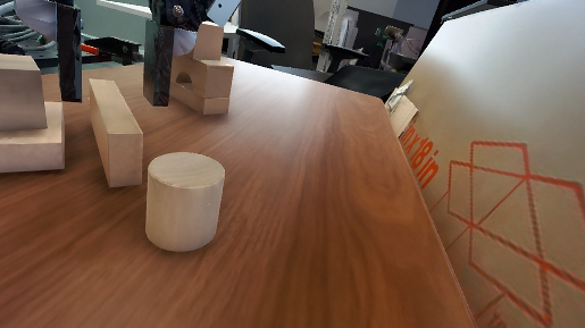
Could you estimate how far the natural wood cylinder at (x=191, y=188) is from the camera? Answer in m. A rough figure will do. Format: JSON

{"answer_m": 0.10}

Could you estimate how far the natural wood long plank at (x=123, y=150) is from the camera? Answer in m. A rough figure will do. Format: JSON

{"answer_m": 0.14}

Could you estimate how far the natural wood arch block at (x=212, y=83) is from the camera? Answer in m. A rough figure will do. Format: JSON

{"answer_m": 0.26}

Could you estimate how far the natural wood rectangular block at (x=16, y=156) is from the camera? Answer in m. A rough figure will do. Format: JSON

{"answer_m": 0.13}

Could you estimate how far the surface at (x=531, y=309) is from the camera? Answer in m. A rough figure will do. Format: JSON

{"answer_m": 0.12}

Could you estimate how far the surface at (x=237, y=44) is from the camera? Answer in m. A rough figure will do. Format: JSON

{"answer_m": 1.27}

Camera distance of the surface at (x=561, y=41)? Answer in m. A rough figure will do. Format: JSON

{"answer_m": 0.20}

